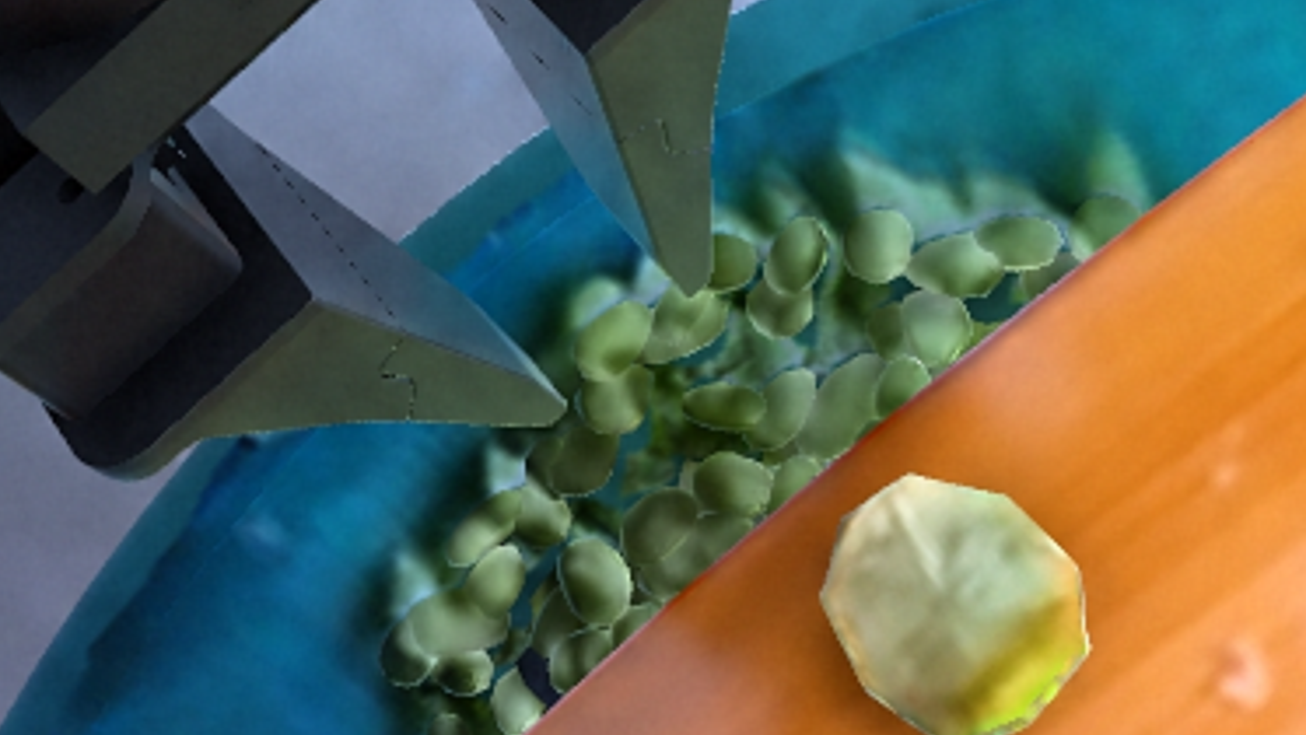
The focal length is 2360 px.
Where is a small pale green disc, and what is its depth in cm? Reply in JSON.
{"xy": [940, 610], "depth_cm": 22.8}
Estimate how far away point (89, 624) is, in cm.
36.0
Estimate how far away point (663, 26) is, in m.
0.23
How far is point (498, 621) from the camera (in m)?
0.38
